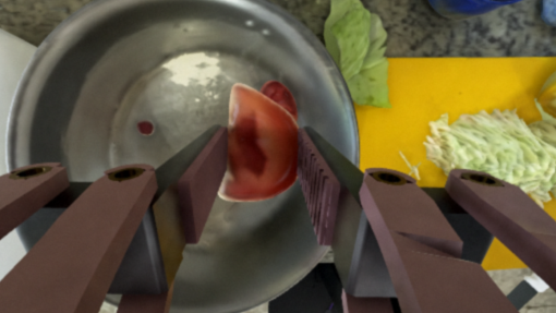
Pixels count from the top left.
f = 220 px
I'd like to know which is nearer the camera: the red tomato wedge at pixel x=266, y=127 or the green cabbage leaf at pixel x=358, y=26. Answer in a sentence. Looking at the red tomato wedge at pixel x=266, y=127 and the green cabbage leaf at pixel x=358, y=26, the camera sits closer to the red tomato wedge.
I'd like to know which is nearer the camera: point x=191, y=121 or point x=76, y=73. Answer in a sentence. Looking at point x=191, y=121 and point x=76, y=73, the camera sits closer to point x=76, y=73.
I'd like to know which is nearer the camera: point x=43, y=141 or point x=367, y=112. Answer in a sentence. Looking at point x=43, y=141 and point x=367, y=112, the camera sits closer to point x=43, y=141.
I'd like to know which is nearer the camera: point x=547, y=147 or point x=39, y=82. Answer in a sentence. Looking at point x=547, y=147 and point x=39, y=82, the camera sits closer to point x=39, y=82.
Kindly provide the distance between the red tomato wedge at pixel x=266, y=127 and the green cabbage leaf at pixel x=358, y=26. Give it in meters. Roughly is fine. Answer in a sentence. Going straight from the red tomato wedge at pixel x=266, y=127 to the green cabbage leaf at pixel x=358, y=26 covers 0.20 m.
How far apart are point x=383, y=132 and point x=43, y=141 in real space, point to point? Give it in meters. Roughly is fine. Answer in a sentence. Taking depth into account, point x=383, y=132 and point x=43, y=141 are 0.34 m apart.
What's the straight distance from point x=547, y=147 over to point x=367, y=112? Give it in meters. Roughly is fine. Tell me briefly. The distance of point x=547, y=147 from point x=367, y=112 is about 0.22 m.
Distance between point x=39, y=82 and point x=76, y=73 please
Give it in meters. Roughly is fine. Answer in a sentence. Taking depth into account, point x=39, y=82 and point x=76, y=73 are 0.03 m apart.
